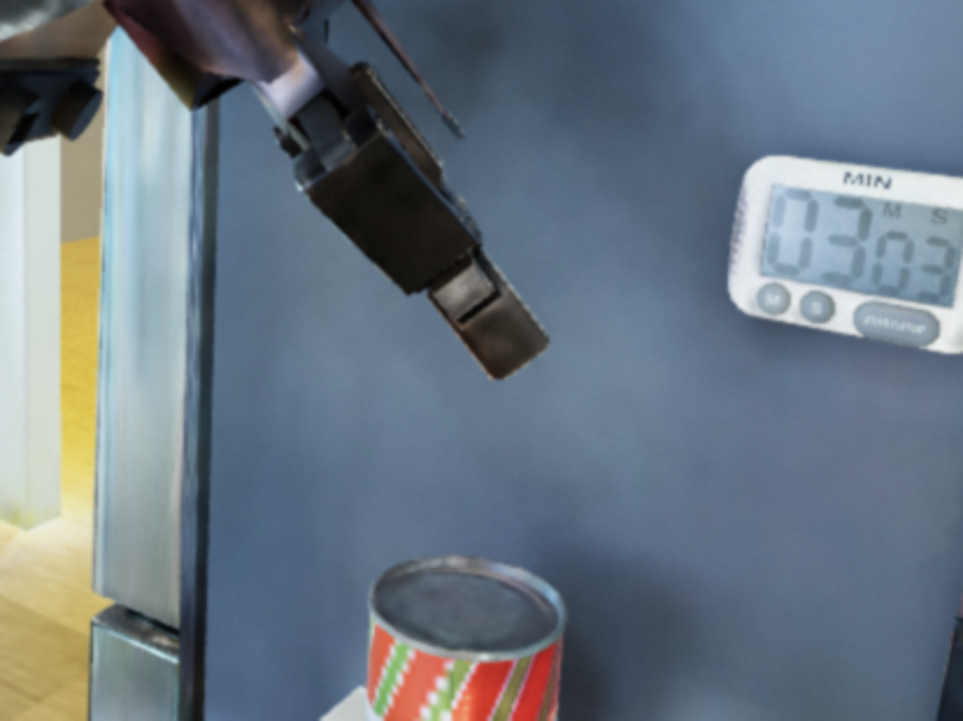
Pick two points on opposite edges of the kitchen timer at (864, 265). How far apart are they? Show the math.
Actual size ≈ 5.8 cm
Edge pixels: (853, 334), (881, 167)
Size in pixels = √((881 - 853)² + (334 - 167)²) = 169 px
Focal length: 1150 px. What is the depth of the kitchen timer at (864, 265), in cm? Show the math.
Distance = focal length · actual size / size in pixels = 1150 · 5.8 / 169 = 39.5 cm
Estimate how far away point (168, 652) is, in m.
0.693
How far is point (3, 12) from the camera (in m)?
0.322
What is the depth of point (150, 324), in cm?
66.3
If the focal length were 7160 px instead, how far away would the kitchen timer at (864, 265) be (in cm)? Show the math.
Distance = focal length · actual size / size in pixels = 7160 · 5.8 / 169 = 245.7 cm
